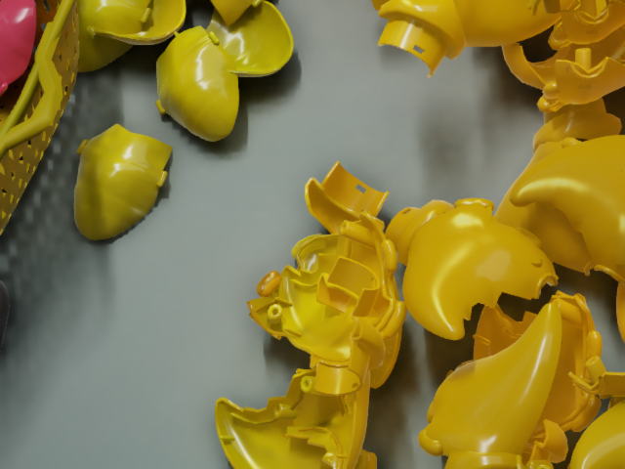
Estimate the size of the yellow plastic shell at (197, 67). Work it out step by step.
True span ≈ 4.3 cm
Opposite edges: (196, 135), (199, 26)
Span in pixels = √((199 - 196)² + (135 - 26)²) = 109 px
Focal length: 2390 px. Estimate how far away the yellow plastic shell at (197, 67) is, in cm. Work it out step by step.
Distance from the camera = focal length × true span / span in pixels = 2390 × 4.3 / 109 = 94.3 cm
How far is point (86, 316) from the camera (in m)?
0.916
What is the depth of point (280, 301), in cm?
87.4
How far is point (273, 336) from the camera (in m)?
0.869
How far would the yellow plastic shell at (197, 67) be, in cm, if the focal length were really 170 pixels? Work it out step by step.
Distance from the camera = focal length × true span / span in pixels = 170 × 4.3 / 109 = 6.7 cm
